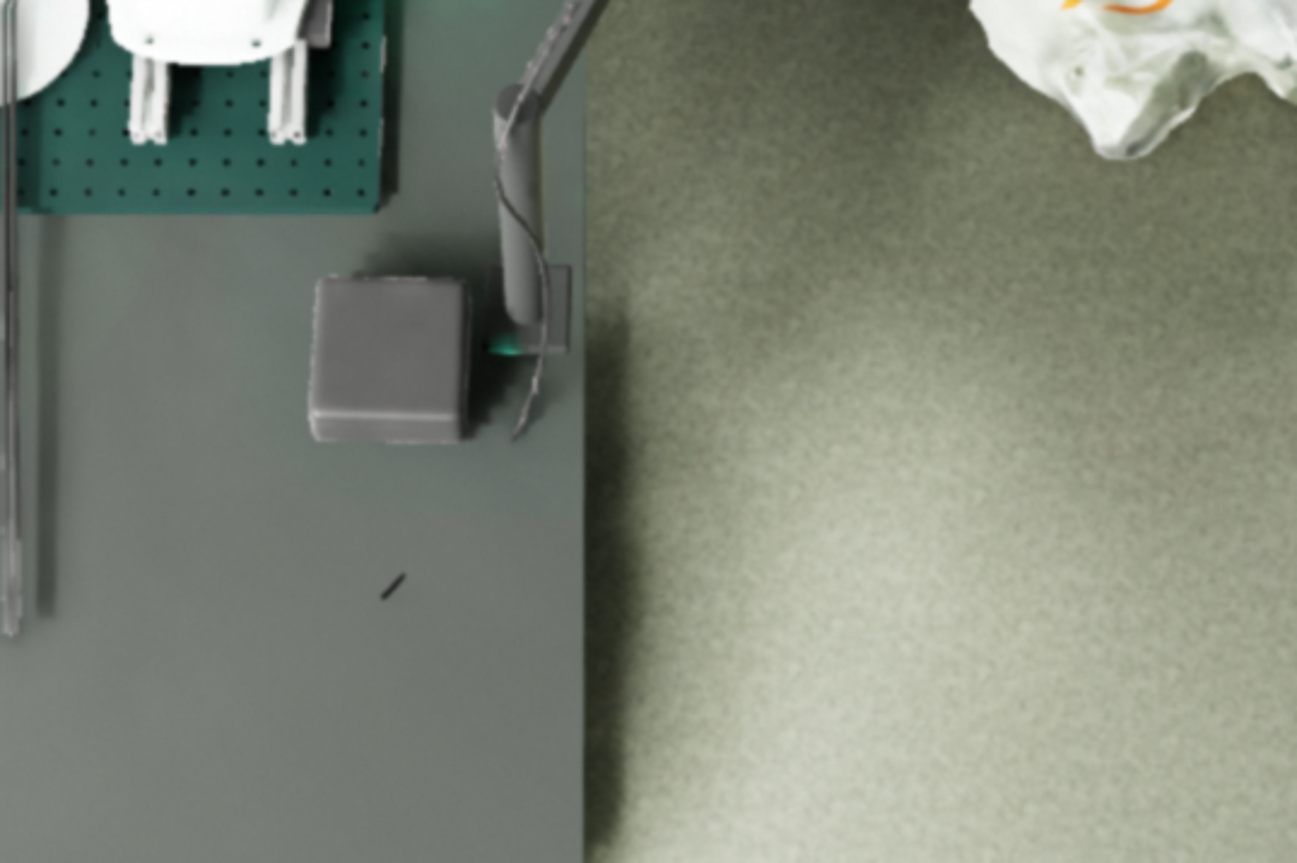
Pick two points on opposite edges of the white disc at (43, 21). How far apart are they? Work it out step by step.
Real size ≈ 5.4 cm
Edge pixels: (17, 21), (86, 21)
Apparent size = 86 − 17 = 69 px
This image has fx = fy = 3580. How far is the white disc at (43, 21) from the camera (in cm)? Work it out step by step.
Distance = focal length × real size / apparent size = 3580 × 5.4 / 69 = 280.2 cm
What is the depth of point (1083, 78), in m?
3.732
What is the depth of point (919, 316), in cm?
371.7
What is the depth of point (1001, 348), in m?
3.704
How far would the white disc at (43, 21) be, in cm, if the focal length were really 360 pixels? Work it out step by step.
Distance = focal length × real size / apparent size = 360 × 5.4 / 69 = 28.2 cm
